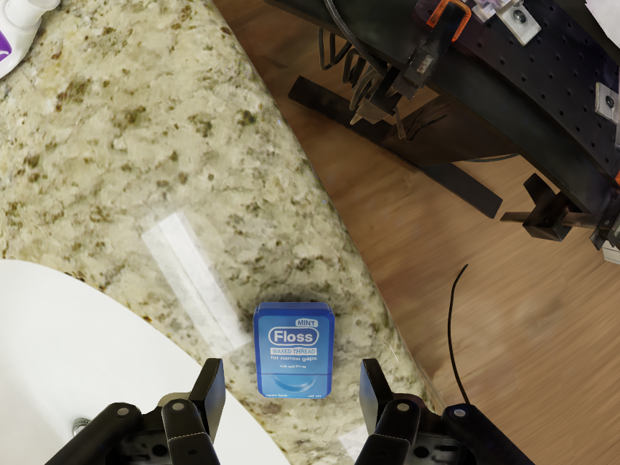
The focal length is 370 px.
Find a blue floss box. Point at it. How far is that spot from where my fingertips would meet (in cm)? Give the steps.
Where the fingertips would meet: at (291, 372), depth ≈ 16.1 cm
Blue floss box: at (285, 339), depth ≈ 17.5 cm
Ahead = object depth − fingertip depth = 17.5 − 16.1 = 1.4 cm
Right of the fingertips ≈ -0.3 cm
Down from the fingertips ≈ -1.3 cm
Straight-line distance = √(ahead² + right² + down²) = √(1.4² + (-0.3)² + (-1.3)²) = 1.9 cm
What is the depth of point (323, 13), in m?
0.254
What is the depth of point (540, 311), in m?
1.066
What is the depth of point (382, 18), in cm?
25.5
